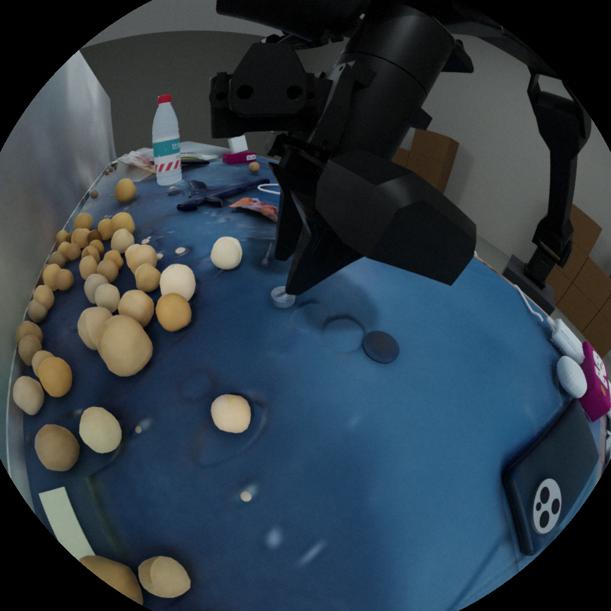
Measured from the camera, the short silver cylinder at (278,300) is 18.5 cm away.
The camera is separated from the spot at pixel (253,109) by 6.3 cm.
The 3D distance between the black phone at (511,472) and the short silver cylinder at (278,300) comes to 22.3 cm.
